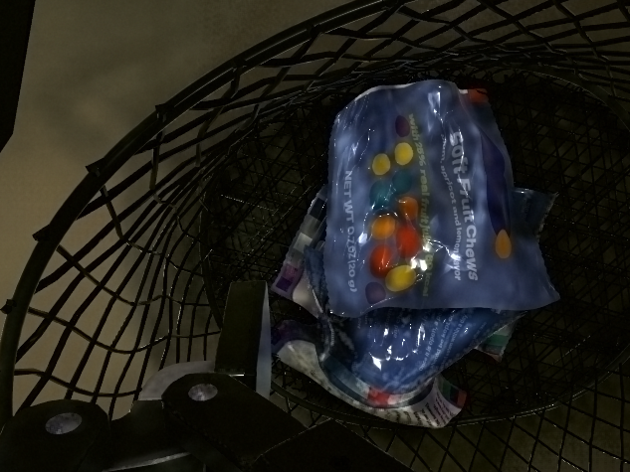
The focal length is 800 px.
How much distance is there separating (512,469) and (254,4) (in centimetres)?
18.4

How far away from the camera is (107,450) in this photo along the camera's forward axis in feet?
0.357

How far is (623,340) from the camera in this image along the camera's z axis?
10.53 inches

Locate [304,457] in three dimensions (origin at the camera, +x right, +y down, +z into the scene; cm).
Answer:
(-0.1, 2.5, 9.1)

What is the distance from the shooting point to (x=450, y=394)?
0.262 metres

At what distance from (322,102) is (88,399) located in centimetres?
13.3

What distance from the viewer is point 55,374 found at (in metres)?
0.276

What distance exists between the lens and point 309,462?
9.0cm

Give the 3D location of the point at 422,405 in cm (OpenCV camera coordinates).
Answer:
(3.3, 5.2, 24.6)

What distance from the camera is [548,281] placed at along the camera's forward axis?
0.758 ft

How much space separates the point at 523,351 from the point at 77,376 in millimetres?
154

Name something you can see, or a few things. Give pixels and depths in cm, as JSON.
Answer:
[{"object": "black wire basket", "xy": [345, 15], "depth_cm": 12.9}, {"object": "blue pack", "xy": [424, 144], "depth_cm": 21.6}]

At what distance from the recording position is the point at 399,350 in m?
0.234

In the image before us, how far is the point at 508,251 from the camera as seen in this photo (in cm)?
22.2

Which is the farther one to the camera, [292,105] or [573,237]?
[573,237]

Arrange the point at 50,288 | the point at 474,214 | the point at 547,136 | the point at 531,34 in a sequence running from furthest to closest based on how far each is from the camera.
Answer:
the point at 50,288 > the point at 547,136 > the point at 474,214 > the point at 531,34

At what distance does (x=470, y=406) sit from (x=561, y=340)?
0.039 meters

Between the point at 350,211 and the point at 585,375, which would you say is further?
the point at 585,375
